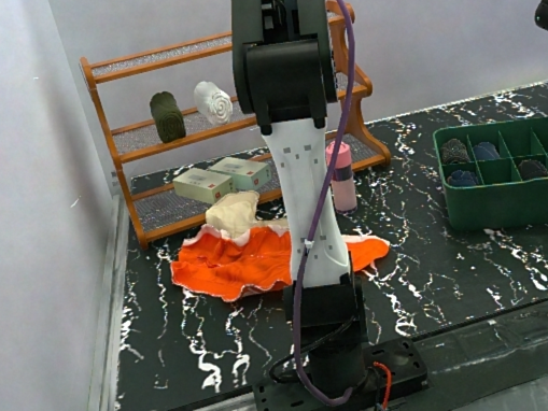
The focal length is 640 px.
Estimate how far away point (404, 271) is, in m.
0.95
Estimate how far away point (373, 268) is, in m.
0.97
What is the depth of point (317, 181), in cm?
63.1
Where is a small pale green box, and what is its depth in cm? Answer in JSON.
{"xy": [249, 176], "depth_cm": 119.0}
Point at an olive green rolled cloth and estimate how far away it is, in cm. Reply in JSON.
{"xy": [160, 104], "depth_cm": 111.8}
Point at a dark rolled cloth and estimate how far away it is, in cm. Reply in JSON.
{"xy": [452, 154], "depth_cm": 111.4}
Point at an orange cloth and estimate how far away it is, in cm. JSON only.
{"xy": [206, 256], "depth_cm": 106.1}
